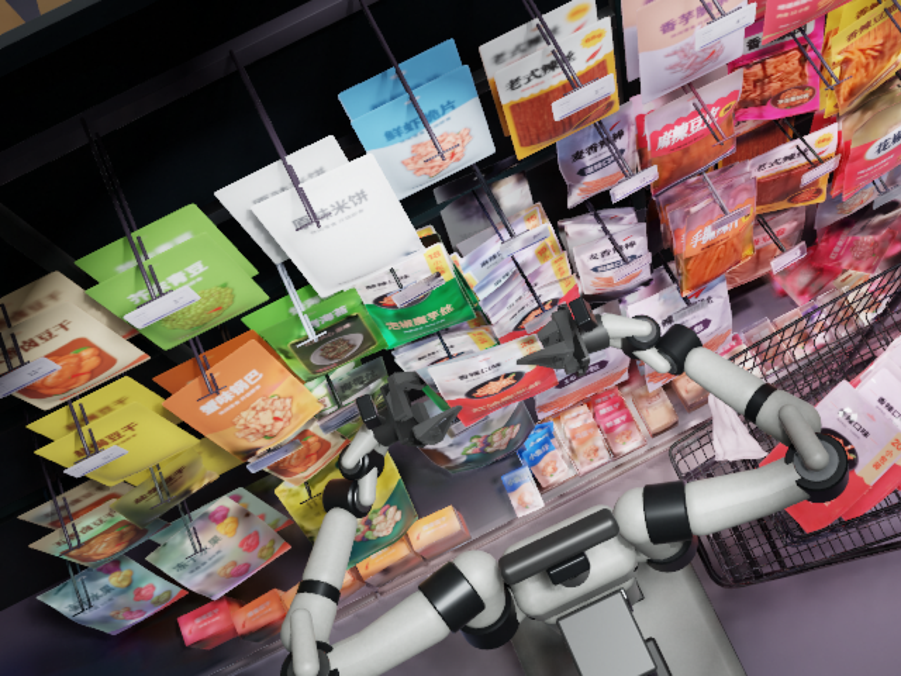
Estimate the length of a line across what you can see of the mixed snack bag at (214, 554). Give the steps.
Real size: about 20.9 cm
Edges: (179, 582), (260, 519)
Size in pixels = sqrt((260 - 179)^2 + (582 - 519)^2) = 103 px
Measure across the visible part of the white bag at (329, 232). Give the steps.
Real size: about 17.0 cm
Edges: (286, 253), (399, 201)
Size in pixels = sqrt((399 - 286)^2 + (253 - 201)^2) = 124 px
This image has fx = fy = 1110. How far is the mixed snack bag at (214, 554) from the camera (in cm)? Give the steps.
Depth = focal length * real size / size in pixels = 1110 * 20.9 / 103 = 225.2 cm
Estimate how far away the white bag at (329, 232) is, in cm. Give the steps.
Depth = focal length * real size / size in pixels = 1110 * 17.0 / 124 = 152.2 cm
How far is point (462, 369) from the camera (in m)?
1.667
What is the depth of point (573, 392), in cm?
257.0
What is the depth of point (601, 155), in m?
1.827
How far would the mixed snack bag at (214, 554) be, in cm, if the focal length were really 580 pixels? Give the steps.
Depth = focal length * real size / size in pixels = 580 * 20.9 / 103 = 117.7 cm
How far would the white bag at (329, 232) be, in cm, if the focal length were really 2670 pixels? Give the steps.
Depth = focal length * real size / size in pixels = 2670 * 17.0 / 124 = 366.0 cm
